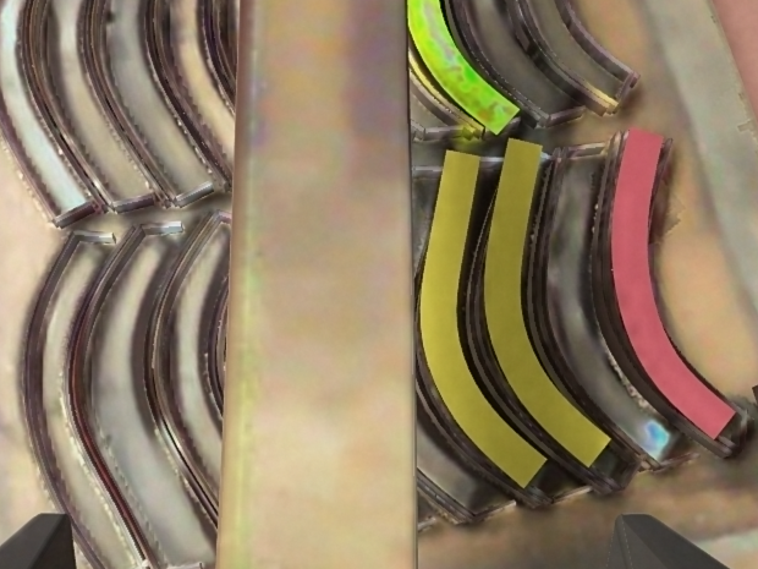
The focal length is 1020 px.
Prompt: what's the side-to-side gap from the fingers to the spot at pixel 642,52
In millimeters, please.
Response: 92 millimeters to the right

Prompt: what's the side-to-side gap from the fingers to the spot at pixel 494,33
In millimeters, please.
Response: 52 millimeters to the right

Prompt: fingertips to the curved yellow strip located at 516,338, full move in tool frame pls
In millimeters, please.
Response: 51 millimeters to the right; 62 millimeters down; 140 millimeters forward

